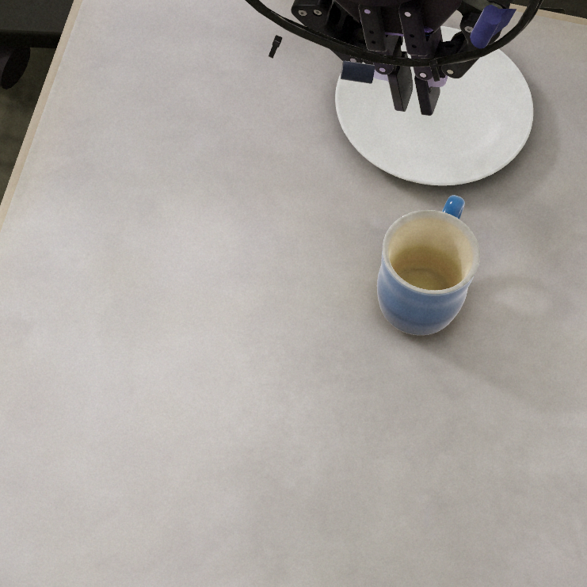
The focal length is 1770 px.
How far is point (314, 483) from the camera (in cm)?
112.5
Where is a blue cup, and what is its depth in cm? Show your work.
Pixel: (411, 268)
Edge pixels: (409, 213), (445, 327)
Span in pixels = √((445 − 409)² + (327 − 213)²) = 120 px
Actual span ≈ 8.0 cm
Depth = focal length × actual span / span in pixels = 1770 × 8.0 / 120 = 118.0 cm
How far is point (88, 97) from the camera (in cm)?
127.6
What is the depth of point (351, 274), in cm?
120.4
